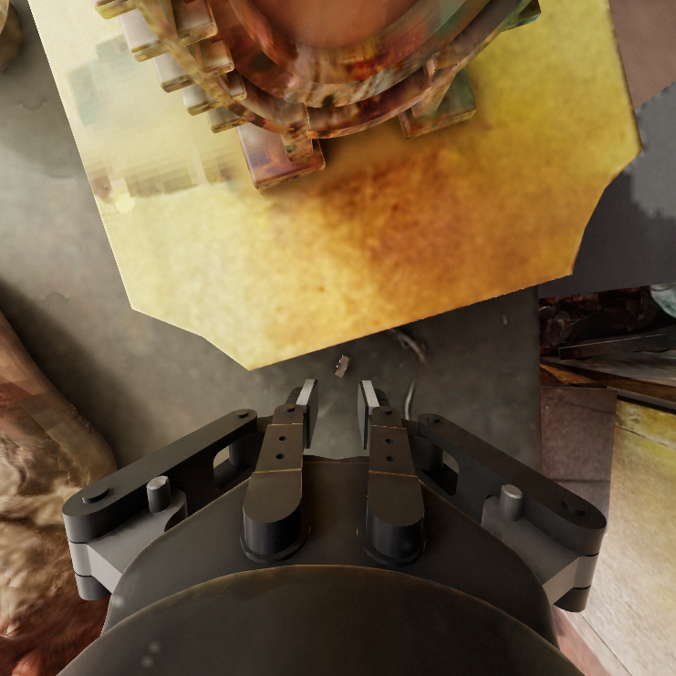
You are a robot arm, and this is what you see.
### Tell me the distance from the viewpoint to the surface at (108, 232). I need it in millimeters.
132 mm.

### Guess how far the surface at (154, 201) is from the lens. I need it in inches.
5.1 in.

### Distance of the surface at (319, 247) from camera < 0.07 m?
No.

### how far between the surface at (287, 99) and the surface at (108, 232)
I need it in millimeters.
106 mm.

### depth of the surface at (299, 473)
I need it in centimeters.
6.6 cm.

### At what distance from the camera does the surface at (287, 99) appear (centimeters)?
9.6 cm.

